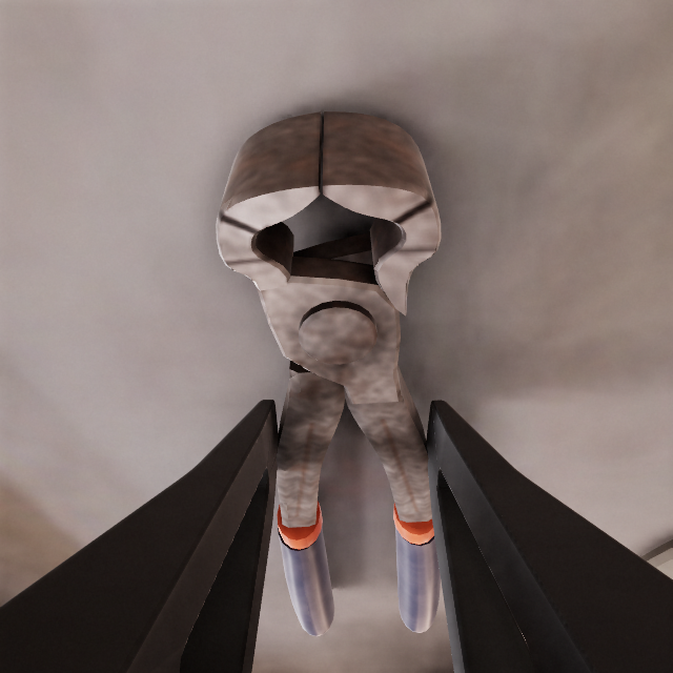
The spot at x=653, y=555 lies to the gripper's right.
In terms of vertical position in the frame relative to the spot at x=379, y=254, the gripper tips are further down.
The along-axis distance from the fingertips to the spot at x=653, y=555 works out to 0.020 m.
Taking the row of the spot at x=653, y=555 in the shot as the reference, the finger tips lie above it.
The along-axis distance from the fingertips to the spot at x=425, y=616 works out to 0.005 m.
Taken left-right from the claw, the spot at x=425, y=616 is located 0.026 m right.
